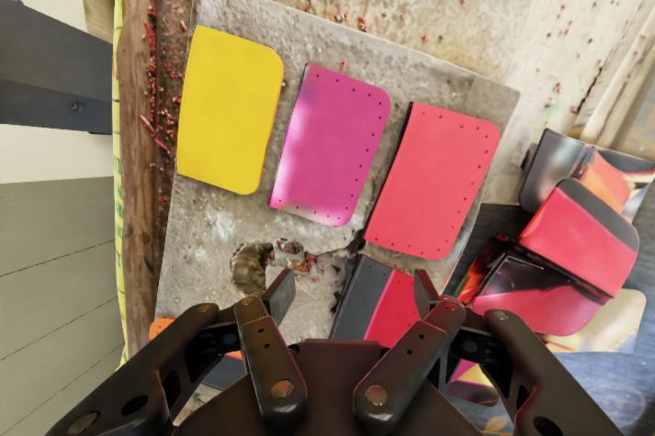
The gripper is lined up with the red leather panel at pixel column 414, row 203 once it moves 4.6 centimetres right and 4.7 centimetres up.
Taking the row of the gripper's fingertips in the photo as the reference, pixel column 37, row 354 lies below it.
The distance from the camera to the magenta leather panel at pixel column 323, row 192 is 18.8 centimetres.
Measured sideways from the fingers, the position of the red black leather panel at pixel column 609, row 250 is 21.6 centimetres right.
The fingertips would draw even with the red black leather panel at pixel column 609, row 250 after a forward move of 5.0 centimetres.
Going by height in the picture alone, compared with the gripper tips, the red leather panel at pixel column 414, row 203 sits higher.
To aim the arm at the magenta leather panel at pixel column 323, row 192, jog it 2.8 centimetres left and 5.5 centimetres up.
